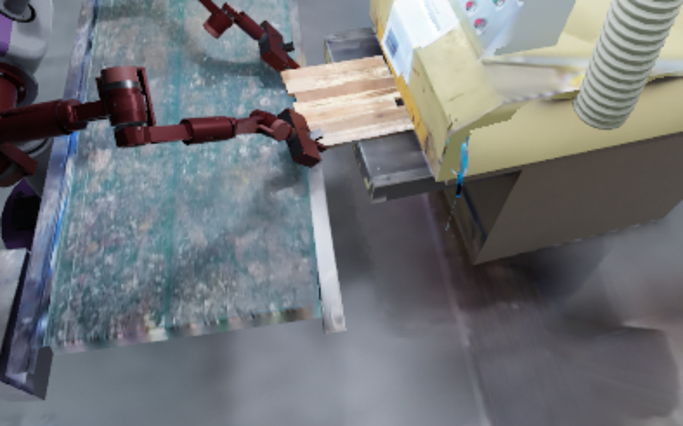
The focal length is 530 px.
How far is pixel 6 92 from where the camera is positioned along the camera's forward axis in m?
1.285

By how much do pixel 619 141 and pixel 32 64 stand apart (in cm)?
166.1

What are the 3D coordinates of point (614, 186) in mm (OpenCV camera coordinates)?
(1040, -102, 1956)

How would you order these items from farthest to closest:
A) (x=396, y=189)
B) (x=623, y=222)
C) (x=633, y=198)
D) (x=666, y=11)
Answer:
1. (x=623, y=222)
2. (x=633, y=198)
3. (x=396, y=189)
4. (x=666, y=11)

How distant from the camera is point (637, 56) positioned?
115.8 cm

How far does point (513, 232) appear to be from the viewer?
2.109m

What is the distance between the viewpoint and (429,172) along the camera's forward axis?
1618 mm

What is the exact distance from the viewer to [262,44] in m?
1.686

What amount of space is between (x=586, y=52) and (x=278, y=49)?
92.5cm

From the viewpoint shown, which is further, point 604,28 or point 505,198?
point 505,198

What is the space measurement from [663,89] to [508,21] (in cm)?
52.0

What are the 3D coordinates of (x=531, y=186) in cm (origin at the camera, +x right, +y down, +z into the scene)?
(65.0, -9.2, 178.0)

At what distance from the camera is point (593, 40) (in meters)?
1.412

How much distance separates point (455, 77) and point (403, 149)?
332 mm

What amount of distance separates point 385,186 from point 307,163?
0.822 feet

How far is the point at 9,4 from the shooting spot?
1315mm

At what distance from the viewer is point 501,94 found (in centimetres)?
131.4

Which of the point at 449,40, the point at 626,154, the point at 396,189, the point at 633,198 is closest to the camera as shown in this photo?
the point at 449,40

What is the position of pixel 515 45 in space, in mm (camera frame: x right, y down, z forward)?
(461, -443, 1364)

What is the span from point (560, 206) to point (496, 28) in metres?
0.933

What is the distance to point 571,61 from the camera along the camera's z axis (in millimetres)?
1372

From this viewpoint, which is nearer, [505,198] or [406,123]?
[406,123]
